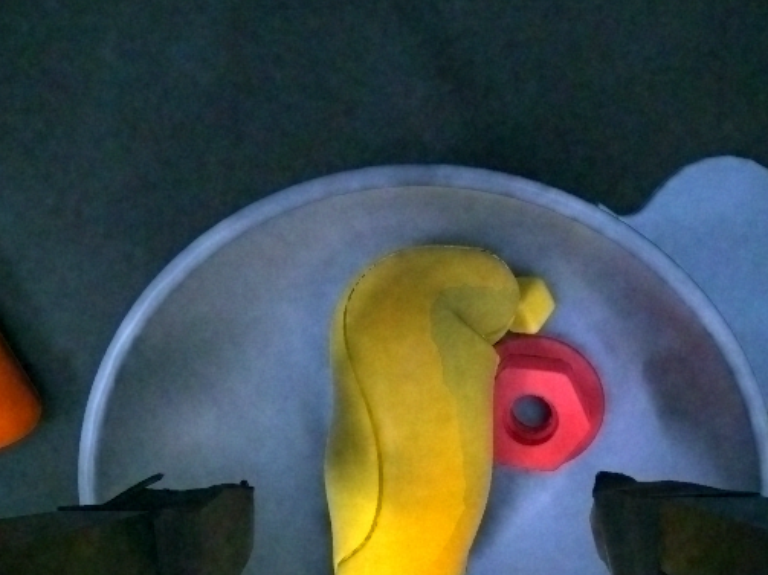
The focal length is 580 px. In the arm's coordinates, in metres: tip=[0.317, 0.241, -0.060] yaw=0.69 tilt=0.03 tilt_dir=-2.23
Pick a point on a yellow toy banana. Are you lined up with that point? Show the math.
Yellow toy banana: pixel (414, 346)
Spot straight below the gripper: (423, 483)
Gap right in the image ≈ -0.002 m
Gap up in the image ≈ 0.025 m
Image right, in the arm's axes = (cos(yaw), sin(yaw)) = (cos(0.69), sin(0.69)) = (0.771, 0.637)
Image up, in the arm's axes = (-sin(yaw), cos(yaw)) = (-0.637, 0.771)
Move = gap right × image right + gap up × image up = -0.002 × (0.771, 0.637) + 0.025 × (-0.637, 0.771) = (-0.017, 0.018) m
Goal = tip + move = (0.317, 0.241) + (-0.017, 0.018) = (0.300, 0.259) m
Distance to move = √((-0.017)² + 0.018²) = 0.025 m
Lined up (within 0.02 m)? 0.025 ≥ 0.02, so no
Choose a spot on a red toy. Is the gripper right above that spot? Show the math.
Red toy: pixel (548, 366)
Spot straight below the gripper: (423, 483)
Gap right in the image ≈ 0.026 m
Gap up in the image ≈ 0.015 m
Image right, in the arm's axes = (cos(yaw), sin(yaw)) = (cos(0.69), sin(0.69)) = (0.771, 0.637)
Image up, in the arm's axes = (-sin(yaw), cos(yaw)) = (-0.637, 0.771)
Move = gap right × image right + gap up × image up = 0.026 × (0.771, 0.637) + 0.015 × (-0.637, 0.771) = (0.010, 0.028) m
Goal = tip + move = (0.317, 0.241) + (0.010, 0.028) = (0.327, 0.269) m
Distance to move = √(0.010² + 0.028²) = 0.030 m
Lined up (within 0.02 m)? 0.030 ≥ 0.02, so no
